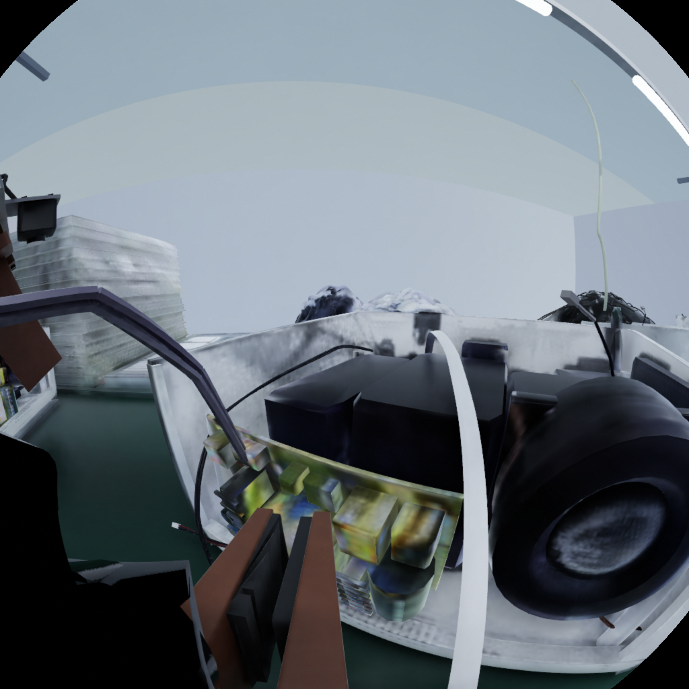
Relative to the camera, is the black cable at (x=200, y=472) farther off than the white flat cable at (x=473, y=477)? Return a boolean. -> true
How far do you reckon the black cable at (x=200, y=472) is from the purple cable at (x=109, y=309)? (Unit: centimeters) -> 9.0 cm or so.
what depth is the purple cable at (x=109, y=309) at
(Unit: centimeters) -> The depth is 5.3 cm.
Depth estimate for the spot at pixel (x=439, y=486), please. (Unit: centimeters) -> The camera is 10.5 cm from the spot at pixel (x=439, y=486).
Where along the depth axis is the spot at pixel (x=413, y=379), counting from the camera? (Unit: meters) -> The spot at pixel (x=413, y=379) sits about 0.146 m away.
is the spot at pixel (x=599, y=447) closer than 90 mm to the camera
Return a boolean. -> true
